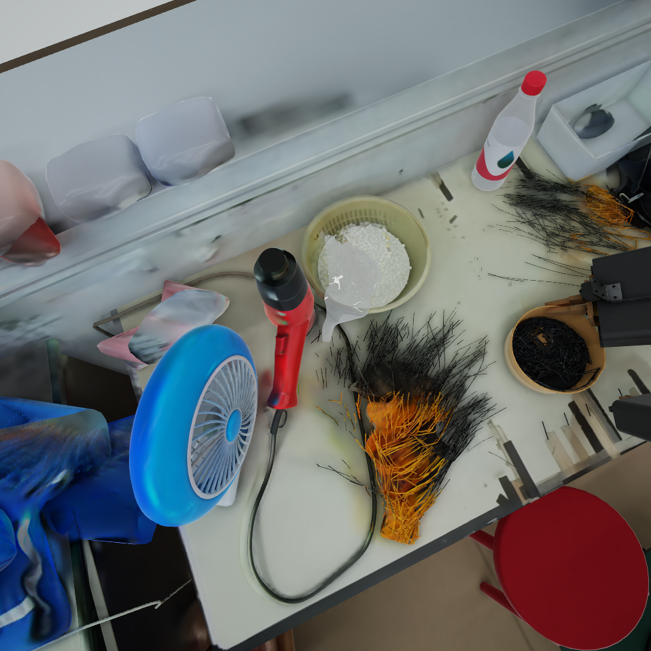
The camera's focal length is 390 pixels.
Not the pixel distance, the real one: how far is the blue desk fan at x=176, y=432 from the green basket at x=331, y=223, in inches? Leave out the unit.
17.6
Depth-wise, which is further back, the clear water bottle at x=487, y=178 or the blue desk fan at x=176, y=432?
clear water bottle
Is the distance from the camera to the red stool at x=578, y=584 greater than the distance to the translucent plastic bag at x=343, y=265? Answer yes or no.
yes
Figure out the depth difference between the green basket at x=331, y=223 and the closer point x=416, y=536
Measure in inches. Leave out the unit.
4.7
